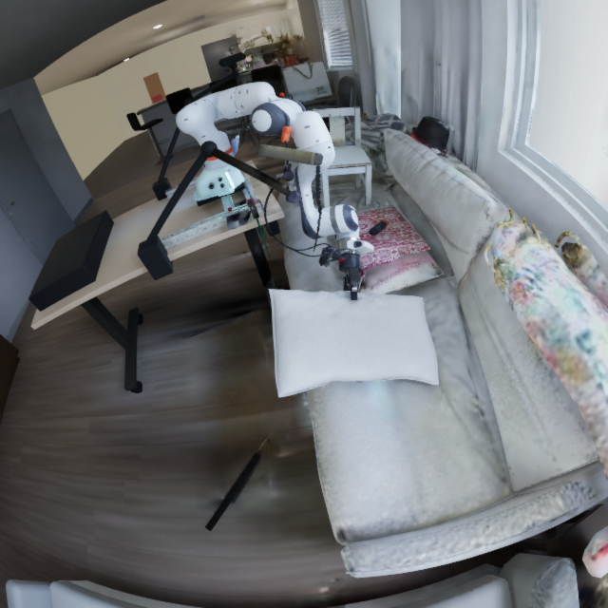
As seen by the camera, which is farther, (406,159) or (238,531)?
(406,159)

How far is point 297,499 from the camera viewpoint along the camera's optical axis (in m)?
1.05

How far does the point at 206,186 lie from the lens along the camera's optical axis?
1073 mm

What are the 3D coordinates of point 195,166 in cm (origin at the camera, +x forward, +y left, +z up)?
(76.5, 31.8, 40.1)

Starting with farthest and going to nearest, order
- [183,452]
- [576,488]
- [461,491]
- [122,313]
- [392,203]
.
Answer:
1. [122,313]
2. [392,203]
3. [183,452]
4. [461,491]
5. [576,488]

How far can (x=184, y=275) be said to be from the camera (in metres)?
2.08

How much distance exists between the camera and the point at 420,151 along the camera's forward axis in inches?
48.18

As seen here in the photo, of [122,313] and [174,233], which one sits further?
[122,313]

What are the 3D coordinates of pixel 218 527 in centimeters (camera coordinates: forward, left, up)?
(99.3, 36.8, -96.8)

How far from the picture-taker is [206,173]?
1048mm

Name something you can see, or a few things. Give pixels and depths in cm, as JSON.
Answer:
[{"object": "off-white back cushion", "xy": [453, 206], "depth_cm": 99.8}, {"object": "white cushion", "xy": [330, 351], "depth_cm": 83.9}, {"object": "colorful floral fabric", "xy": [532, 283], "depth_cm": 62.1}]

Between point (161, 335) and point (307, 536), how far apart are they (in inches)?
56.00

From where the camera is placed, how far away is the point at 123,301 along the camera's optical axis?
2.04 m

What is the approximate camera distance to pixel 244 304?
5.879ft

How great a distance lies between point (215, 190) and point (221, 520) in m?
1.39

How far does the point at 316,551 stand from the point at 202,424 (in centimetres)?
80.5

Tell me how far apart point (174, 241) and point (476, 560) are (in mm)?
1729

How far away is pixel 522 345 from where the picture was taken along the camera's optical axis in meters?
0.71
